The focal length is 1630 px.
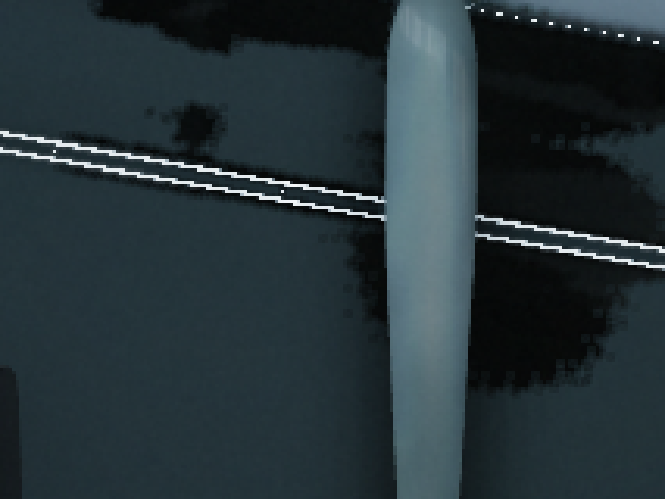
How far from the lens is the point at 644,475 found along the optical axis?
0.237 m

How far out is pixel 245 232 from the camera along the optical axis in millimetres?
228

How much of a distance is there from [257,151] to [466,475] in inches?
2.21

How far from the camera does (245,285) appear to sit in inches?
9.07

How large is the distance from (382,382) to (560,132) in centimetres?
4.4

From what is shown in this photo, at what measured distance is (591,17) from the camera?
0.705ft

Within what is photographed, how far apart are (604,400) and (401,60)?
5.9 cm

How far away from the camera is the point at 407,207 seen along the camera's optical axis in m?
0.218

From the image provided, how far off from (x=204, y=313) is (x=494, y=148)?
47mm

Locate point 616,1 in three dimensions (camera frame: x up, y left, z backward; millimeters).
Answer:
(32, -37, -211)

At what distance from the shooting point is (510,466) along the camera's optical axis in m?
0.237

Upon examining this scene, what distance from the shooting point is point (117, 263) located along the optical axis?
230 mm

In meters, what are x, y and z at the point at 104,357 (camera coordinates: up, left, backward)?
(-0.015, 0.032, -0.235)

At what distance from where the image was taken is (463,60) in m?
0.214
